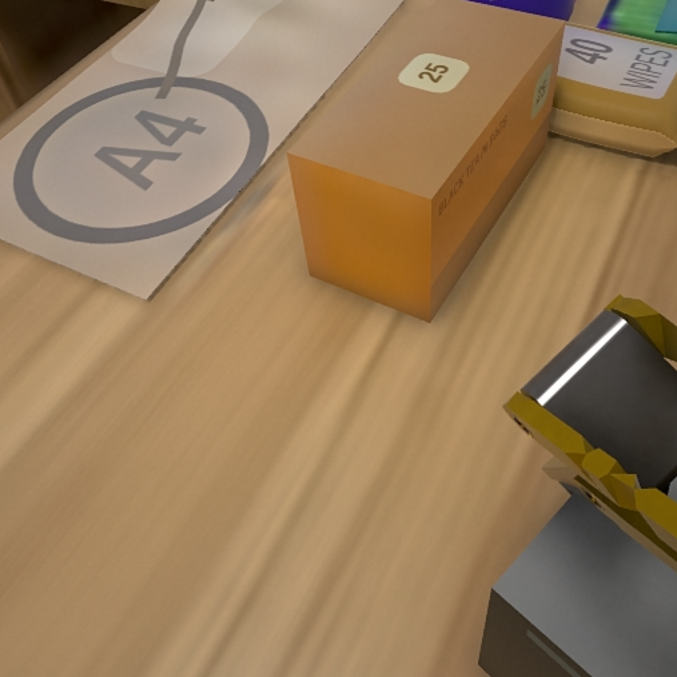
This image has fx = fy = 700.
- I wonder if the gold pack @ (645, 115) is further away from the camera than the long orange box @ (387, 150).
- Yes.
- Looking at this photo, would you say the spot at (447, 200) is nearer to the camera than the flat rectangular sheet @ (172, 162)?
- Yes.
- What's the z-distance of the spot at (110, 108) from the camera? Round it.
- 0.47 m.
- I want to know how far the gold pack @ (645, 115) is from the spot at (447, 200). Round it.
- 0.16 m.
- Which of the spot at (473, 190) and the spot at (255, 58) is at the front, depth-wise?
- The spot at (473, 190).
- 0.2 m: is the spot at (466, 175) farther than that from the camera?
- Yes.
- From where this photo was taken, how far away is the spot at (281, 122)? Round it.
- 0.44 m.
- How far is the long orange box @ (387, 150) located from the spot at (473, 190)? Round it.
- 0.05 m.
